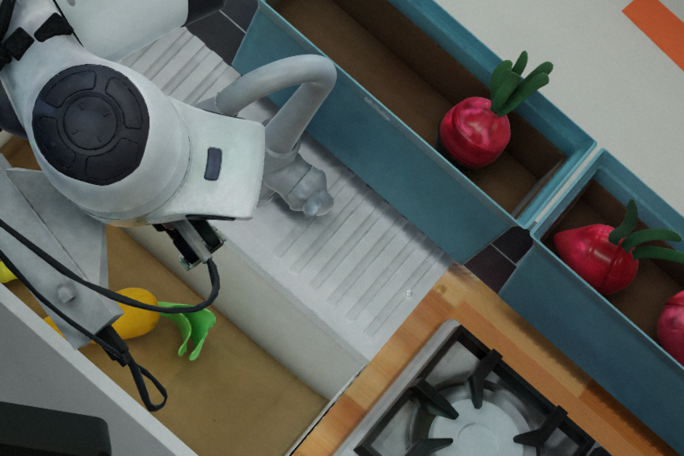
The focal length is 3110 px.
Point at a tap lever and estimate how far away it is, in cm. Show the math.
Pixel: (315, 201)
Endpoints: (298, 183), (330, 209)
Span in pixels = √((330 − 298)² + (209 − 183)²) = 41 px
True span ≈ 3.2 cm
Depth = focal length × true span ÷ span in pixels = 3110 × 3.2 ÷ 41 = 242.7 cm
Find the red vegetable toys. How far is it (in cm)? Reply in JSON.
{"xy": [603, 262], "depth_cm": 225.3}
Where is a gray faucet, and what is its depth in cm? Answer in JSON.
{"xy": [308, 71], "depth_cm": 217.2}
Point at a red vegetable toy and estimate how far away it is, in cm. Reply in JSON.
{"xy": [485, 132], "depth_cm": 226.0}
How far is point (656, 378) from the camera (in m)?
2.28
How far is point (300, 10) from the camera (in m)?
2.32
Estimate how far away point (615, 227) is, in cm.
232.0
